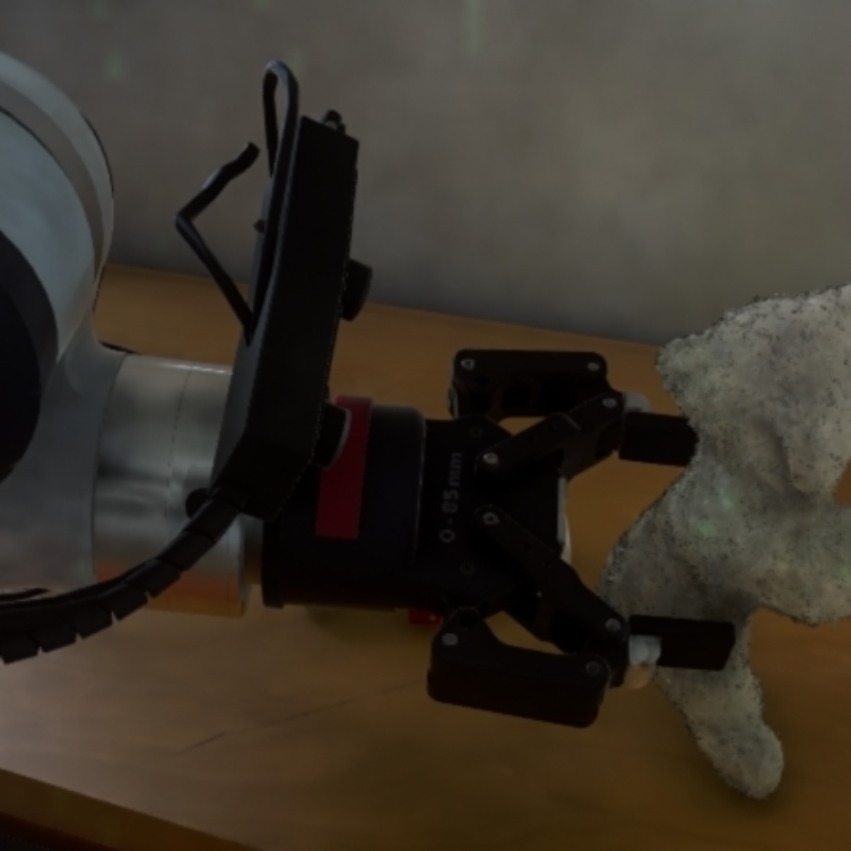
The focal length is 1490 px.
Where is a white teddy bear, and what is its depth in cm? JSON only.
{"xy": [764, 460], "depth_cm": 48.9}
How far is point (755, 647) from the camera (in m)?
0.648
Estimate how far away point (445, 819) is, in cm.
55.3
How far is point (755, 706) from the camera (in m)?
0.558
